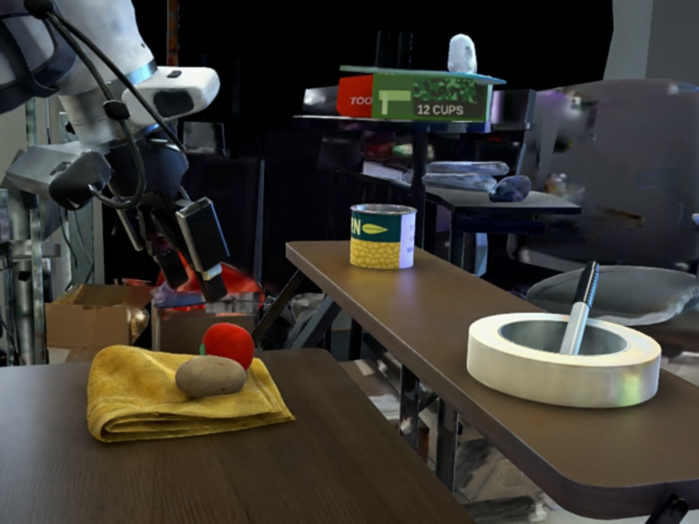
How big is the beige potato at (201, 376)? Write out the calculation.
True size ≈ 6.3 cm
Edge pixels: (174, 379), (244, 372)
Size in pixels = √((244 - 174)² + (379 - 372)²) = 70 px
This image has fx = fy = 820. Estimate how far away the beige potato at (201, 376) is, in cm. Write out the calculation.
Distance = focal length · true size / size in pixels = 820 · 6.3 / 70 = 73.8 cm
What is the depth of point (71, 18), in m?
0.646
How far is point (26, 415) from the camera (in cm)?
75.4
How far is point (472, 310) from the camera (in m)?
0.658
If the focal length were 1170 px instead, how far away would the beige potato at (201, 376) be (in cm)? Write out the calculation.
Distance = focal length · true size / size in pixels = 1170 · 6.3 / 70 = 105.3 cm
